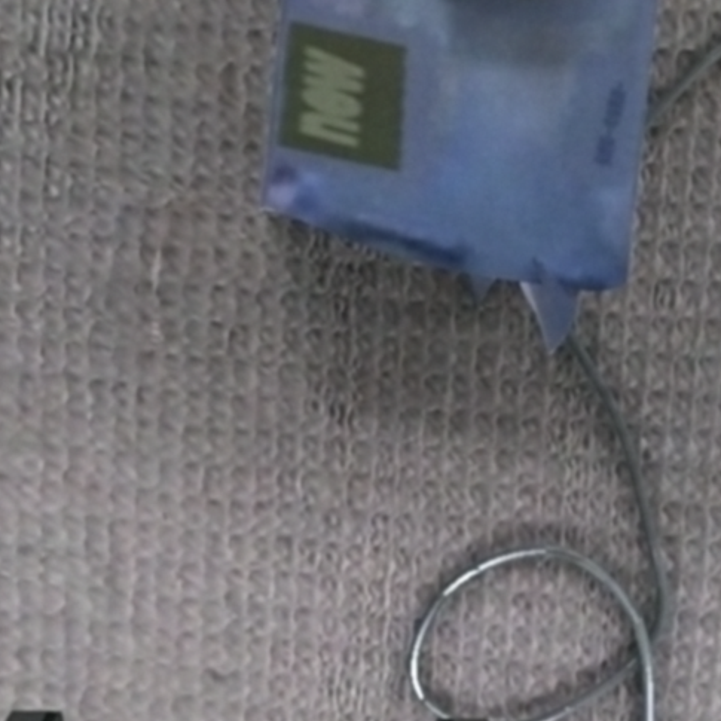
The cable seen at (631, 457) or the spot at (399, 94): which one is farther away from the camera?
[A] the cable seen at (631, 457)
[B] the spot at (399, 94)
[A]
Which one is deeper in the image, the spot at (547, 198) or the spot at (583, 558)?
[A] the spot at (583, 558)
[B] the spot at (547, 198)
[A]
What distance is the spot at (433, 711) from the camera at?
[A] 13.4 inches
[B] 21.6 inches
[A]
